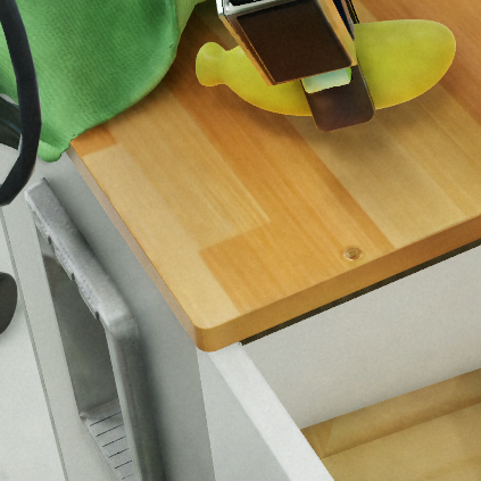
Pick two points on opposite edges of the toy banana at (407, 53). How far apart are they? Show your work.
True size ≈ 2.9 cm
Edges: (397, 20), (421, 94)
Apparent size = √((421 − 397)² + (94 − 20)²) = 78 px
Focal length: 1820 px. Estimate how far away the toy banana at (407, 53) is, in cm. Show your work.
Distance from the camera = focal length × true size ÷ apparent size = 1820 × 2.9 ÷ 78 = 67.7 cm
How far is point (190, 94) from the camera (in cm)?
70.9
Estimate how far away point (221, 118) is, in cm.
69.7
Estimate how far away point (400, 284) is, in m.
0.648
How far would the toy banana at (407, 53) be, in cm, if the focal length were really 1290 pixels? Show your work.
Distance from the camera = focal length × true size ÷ apparent size = 1290 × 2.9 ÷ 78 = 48.0 cm
